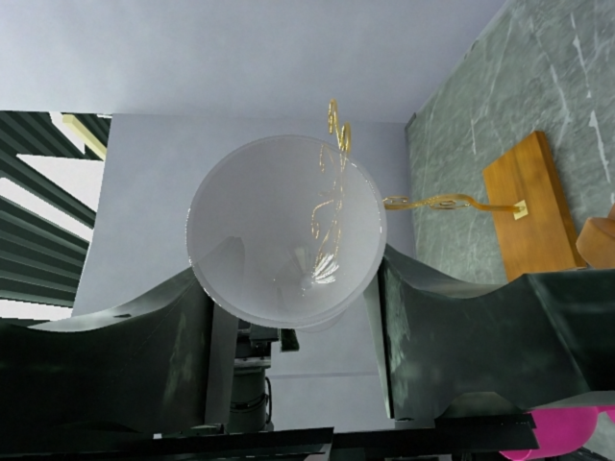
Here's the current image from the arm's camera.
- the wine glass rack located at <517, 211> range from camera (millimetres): 487
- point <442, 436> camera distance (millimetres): 68
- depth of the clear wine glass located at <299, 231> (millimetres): 165
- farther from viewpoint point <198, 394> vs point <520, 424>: point <198, 394>
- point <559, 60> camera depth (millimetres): 449
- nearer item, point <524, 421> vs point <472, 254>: point <524, 421>
